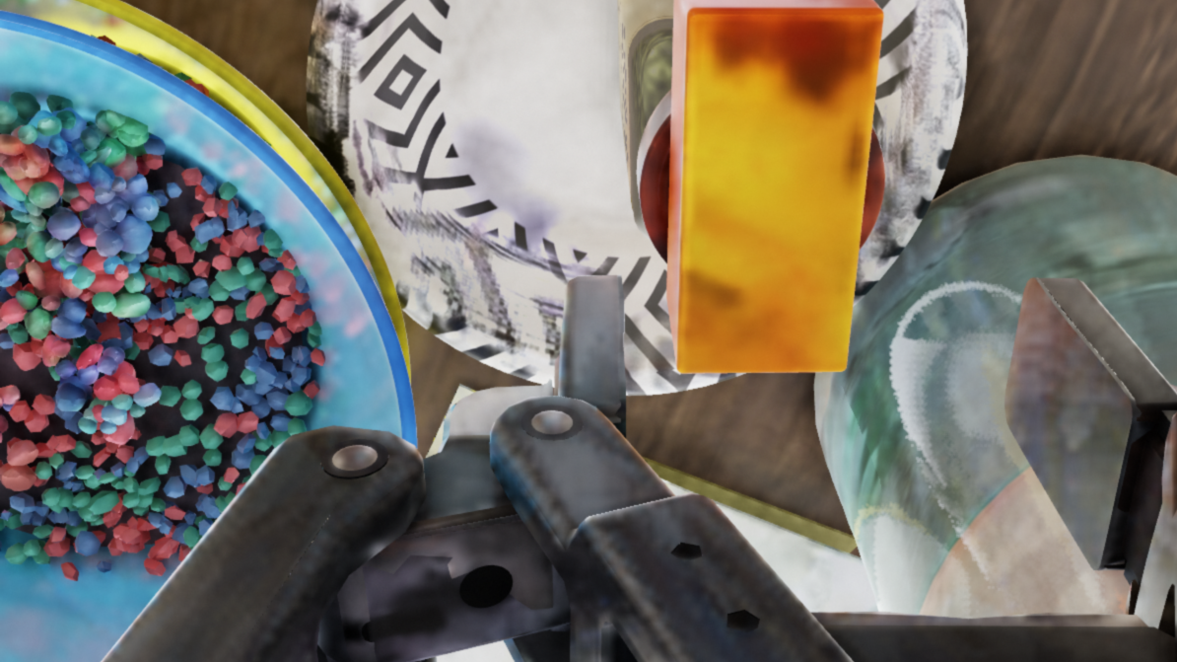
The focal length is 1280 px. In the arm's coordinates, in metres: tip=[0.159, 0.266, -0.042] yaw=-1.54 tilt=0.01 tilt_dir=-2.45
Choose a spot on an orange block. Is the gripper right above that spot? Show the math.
Orange block: at (751, 30)
Spot straight below the gripper: (782, 238)
Error right in the picture ≈ -0.006 m
Error up in the picture ≈ 0.032 m
Picture right, in the arm's axes = (cos(yaw), sin(yaw)) = (cos(-1.54), sin(-1.54)) = (0.031, -1.000)
Picture up, in the arm's axes = (-sin(yaw), cos(yaw)) = (1.000, 0.031)
Move = error right × picture right + error up × picture up = -0.006 × (0.031, -1.000) + 0.032 × (1.000, 0.031) = (0.032, 0.007) m
Goal = tip + move = (0.159, 0.266) + (0.032, 0.007) = (0.191, 0.273) m
Length of the move = √(0.032² + 0.007²) = 0.033 m
Lined up (within 0.02 m)? 0.033 ≥ 0.02, so no
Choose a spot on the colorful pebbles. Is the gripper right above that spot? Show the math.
Colorful pebbles: at (73, 389)
Spot straight below the gripper: (782, 238)
Error right in the picture ≈ -0.152 m
Error up in the picture ≈ -0.072 m
Picture right, in the arm's axes = (cos(yaw), sin(yaw)) = (cos(-1.54), sin(-1.54)) = (0.031, -1.000)
Picture up, in the arm's axes = (-sin(yaw), cos(yaw)) = (1.000, 0.031)
Move = error right × picture right + error up × picture up = -0.152 × (0.031, -1.000) + (-0.072) × (1.000, 0.031) = (-0.077, 0.150) m
Goal = tip + move = (0.159, 0.266) + (-0.077, 0.150) = (0.082, 0.416) m
Length of the move = √((-0.077)² + 0.150²) = 0.169 m
Lined up (within 0.02 m)? 0.169 ≥ 0.02, so no
